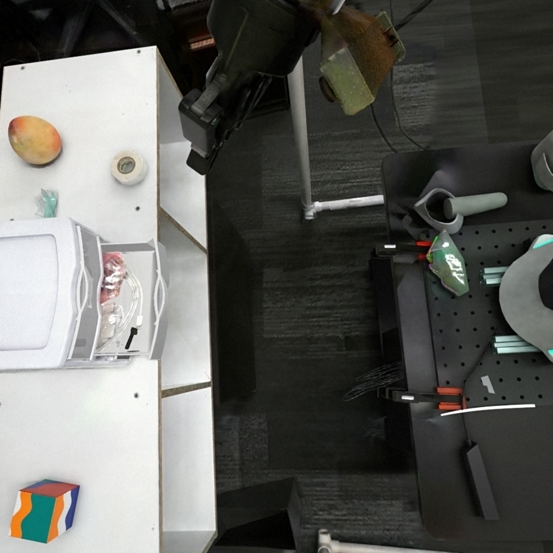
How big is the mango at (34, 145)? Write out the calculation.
Real size ≈ 7.6 cm
Opposite edges: (34, 116), (34, 164)
Apparent size = 164 − 116 = 48 px
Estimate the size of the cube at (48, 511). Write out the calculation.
Real size ≈ 8.1 cm
Opposite edges: (15, 504), (73, 516)
Apparent size = √((73 − 15)² + (516 − 504)²) = 59 px
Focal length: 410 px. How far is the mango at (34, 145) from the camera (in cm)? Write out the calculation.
Depth = focal length × real size ÷ apparent size = 410 × 7.6 ÷ 48 = 64.9 cm
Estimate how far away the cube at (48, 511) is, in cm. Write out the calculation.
Depth = focal length × real size ÷ apparent size = 410 × 8.1 ÷ 59 = 56.3 cm
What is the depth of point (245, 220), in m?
1.558
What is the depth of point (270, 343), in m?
1.456
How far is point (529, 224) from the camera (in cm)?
65.3
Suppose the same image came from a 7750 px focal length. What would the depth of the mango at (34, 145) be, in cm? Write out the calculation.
Depth = focal length × real size ÷ apparent size = 7750 × 7.6 ÷ 48 = 1227.1 cm
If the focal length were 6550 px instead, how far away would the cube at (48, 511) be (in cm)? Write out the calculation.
Depth = focal length × real size ÷ apparent size = 6550 × 8.1 ÷ 59 = 899.2 cm
